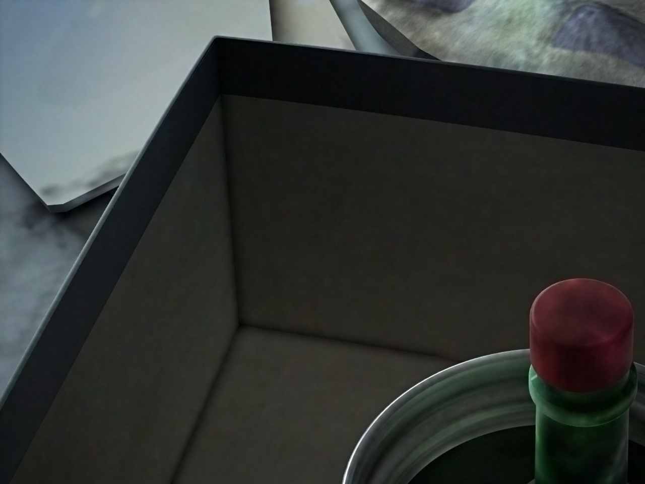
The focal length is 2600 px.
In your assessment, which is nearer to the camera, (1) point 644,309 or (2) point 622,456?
(2) point 622,456

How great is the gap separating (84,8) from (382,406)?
22.6 cm

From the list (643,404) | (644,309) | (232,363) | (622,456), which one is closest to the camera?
(622,456)

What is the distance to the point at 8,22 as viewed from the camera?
38.10 inches

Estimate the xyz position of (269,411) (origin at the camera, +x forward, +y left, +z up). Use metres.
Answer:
(0.830, 0.017, -0.054)

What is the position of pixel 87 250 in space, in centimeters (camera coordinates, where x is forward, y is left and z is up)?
(71.5, 6.5, -0.2)

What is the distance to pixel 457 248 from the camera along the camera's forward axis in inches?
31.60

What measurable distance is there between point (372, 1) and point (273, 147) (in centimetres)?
15.2

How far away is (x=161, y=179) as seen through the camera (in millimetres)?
759

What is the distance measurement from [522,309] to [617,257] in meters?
0.042

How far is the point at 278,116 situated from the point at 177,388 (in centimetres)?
9.1

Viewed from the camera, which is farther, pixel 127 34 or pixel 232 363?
pixel 127 34

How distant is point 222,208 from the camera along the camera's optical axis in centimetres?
81.8

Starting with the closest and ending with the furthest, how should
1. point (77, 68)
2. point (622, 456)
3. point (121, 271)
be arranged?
1. point (622, 456)
2. point (121, 271)
3. point (77, 68)

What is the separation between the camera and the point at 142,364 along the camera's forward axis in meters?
0.772

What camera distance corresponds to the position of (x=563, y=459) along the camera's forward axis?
614 millimetres

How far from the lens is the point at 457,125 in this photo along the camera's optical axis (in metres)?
0.770

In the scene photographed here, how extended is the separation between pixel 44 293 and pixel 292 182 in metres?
0.120

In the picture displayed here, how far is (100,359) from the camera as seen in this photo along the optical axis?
737mm

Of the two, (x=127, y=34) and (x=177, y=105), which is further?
(x=127, y=34)

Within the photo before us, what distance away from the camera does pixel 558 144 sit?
76.2 centimetres

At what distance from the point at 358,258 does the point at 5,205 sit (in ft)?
0.518

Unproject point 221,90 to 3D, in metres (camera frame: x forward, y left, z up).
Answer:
(0.791, 0.031, 0.046)
